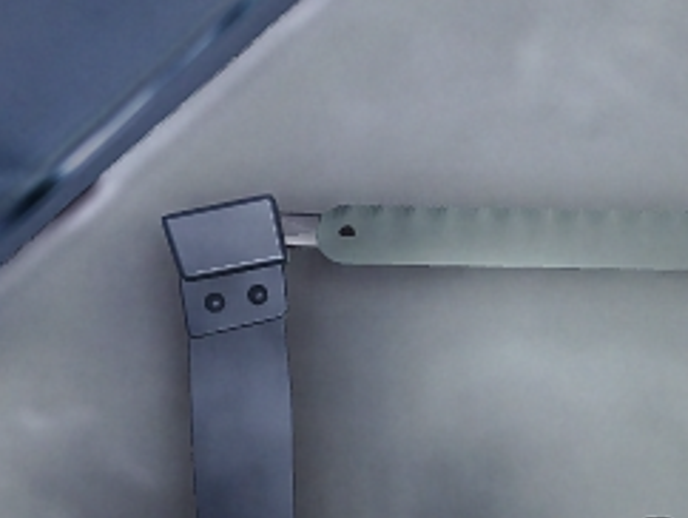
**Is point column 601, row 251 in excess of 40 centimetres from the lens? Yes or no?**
No.

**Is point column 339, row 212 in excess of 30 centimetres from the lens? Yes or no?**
No.

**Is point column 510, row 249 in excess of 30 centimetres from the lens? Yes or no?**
No.

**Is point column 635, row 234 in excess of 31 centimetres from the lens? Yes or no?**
No.

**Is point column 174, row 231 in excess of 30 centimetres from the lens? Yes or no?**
No.

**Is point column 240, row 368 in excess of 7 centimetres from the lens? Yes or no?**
Yes.

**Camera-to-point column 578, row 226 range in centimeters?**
Roughly 16.7 centimetres.

